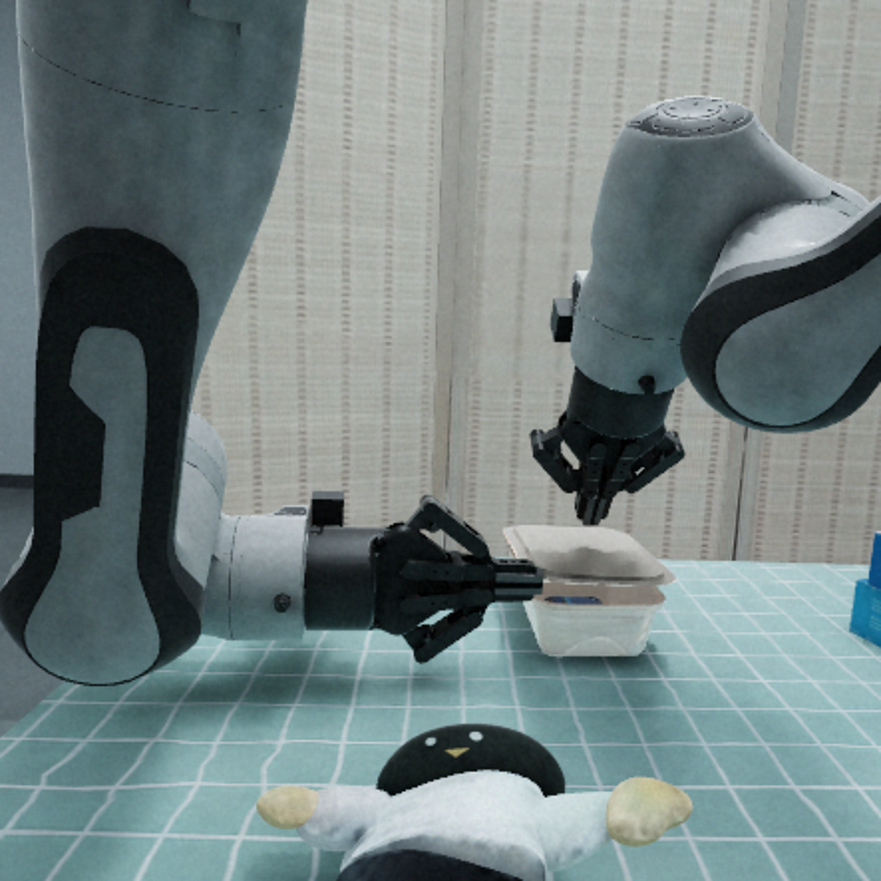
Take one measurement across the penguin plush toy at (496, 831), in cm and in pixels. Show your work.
Actual size ≈ 17.1 cm
Opposite edges: (296, 831), (668, 831)
Size in the image = 668 - 296 = 372 px
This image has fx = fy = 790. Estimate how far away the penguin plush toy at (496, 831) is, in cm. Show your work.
Depth = focal length * actual size / size in the image = 790 * 17.1 / 372 = 36.3 cm
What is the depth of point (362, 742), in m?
0.504
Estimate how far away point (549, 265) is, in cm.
123.9
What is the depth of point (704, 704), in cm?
57.0
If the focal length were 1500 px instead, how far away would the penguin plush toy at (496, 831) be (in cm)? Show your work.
Depth = focal length * actual size / size in the image = 1500 * 17.1 / 372 = 69.0 cm
